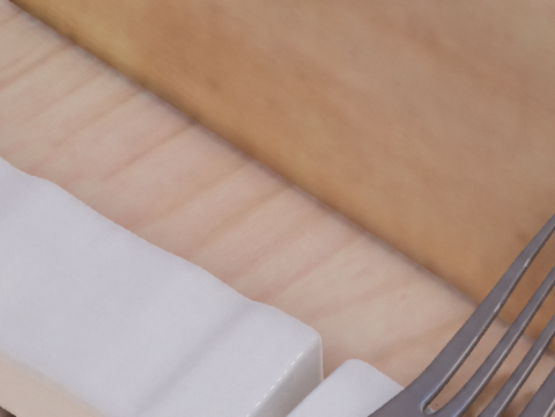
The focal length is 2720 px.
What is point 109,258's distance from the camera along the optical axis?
21.43 inches

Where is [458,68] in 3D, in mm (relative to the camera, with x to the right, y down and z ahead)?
(35, -27, 532)

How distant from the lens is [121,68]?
2.018 ft

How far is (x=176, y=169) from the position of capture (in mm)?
593

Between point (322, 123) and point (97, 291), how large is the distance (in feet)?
0.215

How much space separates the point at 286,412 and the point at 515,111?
7.3cm

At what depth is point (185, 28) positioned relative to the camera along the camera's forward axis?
23.22 inches

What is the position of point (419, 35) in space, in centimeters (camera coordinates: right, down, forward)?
(2.8, -3.4, 53.5)

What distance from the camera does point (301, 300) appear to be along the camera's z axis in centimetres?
56.4

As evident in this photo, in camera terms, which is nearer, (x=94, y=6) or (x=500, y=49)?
(x=500, y=49)

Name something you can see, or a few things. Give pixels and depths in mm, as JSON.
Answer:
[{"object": "silver fork", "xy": [467, 333], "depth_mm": 514}]

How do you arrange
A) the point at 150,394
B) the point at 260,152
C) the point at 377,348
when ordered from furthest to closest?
the point at 260,152 > the point at 377,348 > the point at 150,394

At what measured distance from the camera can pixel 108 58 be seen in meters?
0.617

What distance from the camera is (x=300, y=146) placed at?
58.2cm

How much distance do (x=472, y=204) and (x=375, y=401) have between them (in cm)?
5.5

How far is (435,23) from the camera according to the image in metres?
0.530

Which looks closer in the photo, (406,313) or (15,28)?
(406,313)

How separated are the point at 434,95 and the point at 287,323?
0.055 metres
